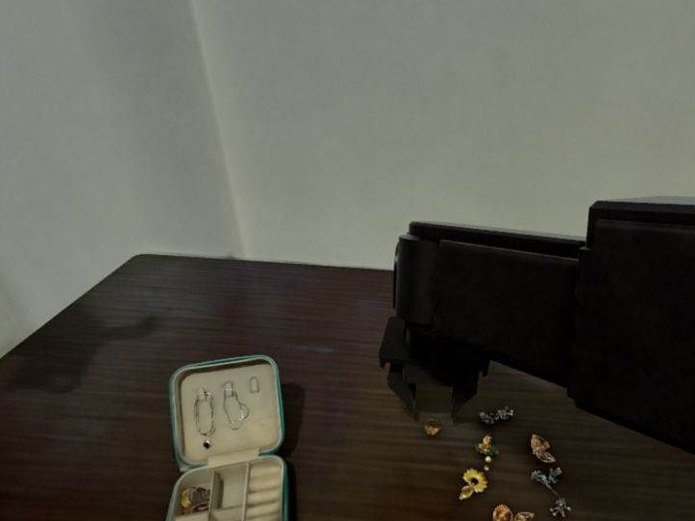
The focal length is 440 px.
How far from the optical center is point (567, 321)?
0.654 feet

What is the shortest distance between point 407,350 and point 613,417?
0.23 meters

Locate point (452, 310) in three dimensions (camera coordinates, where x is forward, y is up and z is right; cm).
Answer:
(26.6, -3.2, 6.8)

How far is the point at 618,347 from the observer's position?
0.540 ft

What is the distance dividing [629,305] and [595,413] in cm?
6.4

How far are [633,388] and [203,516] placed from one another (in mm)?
381

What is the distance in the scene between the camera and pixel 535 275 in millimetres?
214

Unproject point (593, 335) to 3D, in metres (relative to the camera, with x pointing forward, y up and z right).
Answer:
(0.174, -0.033, 0.109)

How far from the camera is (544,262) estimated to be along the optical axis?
0.688 feet

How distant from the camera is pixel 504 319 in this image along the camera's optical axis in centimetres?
23.2

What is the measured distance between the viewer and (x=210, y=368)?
0.47 m

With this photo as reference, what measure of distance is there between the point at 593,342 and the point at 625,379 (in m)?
0.02

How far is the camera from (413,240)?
0.29 m

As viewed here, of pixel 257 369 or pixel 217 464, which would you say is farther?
pixel 257 369

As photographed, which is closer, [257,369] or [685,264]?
[685,264]

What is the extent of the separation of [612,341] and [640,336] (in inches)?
0.47

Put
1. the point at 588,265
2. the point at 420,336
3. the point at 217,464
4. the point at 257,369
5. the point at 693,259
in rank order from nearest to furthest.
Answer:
the point at 693,259 → the point at 588,265 → the point at 420,336 → the point at 217,464 → the point at 257,369

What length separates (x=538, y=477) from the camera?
0.40m

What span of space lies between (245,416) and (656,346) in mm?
401

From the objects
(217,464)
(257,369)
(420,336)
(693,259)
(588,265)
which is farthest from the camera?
(257,369)

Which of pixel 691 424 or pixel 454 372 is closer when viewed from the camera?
pixel 691 424

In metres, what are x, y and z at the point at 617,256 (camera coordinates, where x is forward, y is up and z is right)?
(0.162, 0.002, 0.111)

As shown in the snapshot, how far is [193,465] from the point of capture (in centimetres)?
44.2
